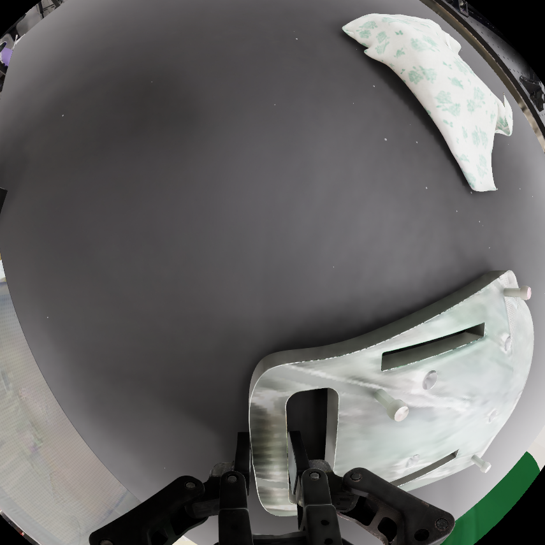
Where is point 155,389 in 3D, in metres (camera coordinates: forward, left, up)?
(0.131, 0.075, -0.077)

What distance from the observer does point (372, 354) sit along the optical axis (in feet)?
0.370

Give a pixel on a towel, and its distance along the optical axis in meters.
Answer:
[448,99], 0.117 meters

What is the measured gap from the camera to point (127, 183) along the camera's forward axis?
0.132 meters

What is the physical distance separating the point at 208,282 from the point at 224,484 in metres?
0.107

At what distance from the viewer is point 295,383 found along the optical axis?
10.9 centimetres

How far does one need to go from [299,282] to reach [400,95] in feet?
0.598

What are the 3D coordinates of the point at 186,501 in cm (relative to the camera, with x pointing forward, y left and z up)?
(6.1, 3.2, -9.3)

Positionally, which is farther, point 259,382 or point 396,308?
point 396,308

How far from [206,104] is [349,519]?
0.259m

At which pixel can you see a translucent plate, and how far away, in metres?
[440,392], 0.117 metres

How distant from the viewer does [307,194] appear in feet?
0.453

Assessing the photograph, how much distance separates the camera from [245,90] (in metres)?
0.137

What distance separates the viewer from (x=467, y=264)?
0.145 m

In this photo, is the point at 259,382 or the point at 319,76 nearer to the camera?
the point at 259,382

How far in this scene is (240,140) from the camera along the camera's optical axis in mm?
136

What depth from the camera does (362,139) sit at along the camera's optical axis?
0.463 ft

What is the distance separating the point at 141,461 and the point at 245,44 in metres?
0.357
